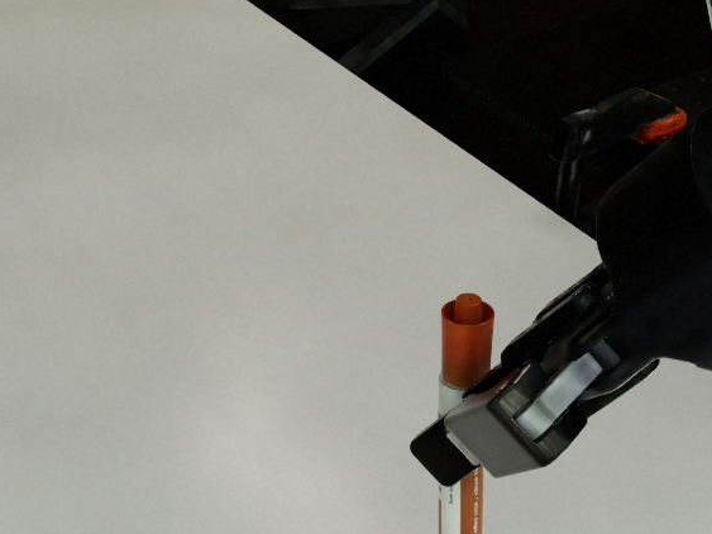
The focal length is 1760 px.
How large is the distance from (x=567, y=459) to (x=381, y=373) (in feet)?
0.43

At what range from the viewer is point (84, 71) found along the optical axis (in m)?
1.39

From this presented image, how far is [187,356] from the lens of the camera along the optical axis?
3.446 ft

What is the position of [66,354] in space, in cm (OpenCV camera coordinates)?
(-17.4, 5.3, 105.4)

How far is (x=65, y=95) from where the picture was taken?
1358 millimetres

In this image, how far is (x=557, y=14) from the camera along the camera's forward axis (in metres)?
2.55

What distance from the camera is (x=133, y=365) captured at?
3.424ft

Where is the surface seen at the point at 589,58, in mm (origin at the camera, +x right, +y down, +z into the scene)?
(177, -157, 1344)

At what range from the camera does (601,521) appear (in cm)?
91.3

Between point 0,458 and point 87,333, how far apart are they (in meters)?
0.13

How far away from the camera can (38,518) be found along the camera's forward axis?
92.4 centimetres

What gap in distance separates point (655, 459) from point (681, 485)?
2.4cm

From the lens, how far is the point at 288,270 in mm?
1131

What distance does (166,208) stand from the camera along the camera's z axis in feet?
3.95

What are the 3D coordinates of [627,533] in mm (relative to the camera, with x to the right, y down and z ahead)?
(139, 136, 905)
